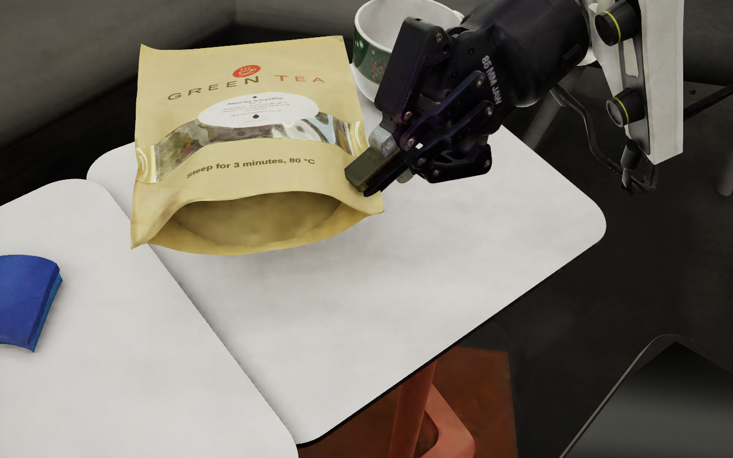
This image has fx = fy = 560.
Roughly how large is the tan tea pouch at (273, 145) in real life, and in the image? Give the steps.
Real size ≈ 16.1 cm
Opposite edges: (135, 152), (366, 141)
Apparent size = √((366 − 135)² + (152 − 141)²) = 231 px
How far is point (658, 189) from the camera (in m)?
1.519
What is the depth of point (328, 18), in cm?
115.5
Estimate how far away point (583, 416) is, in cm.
108.8
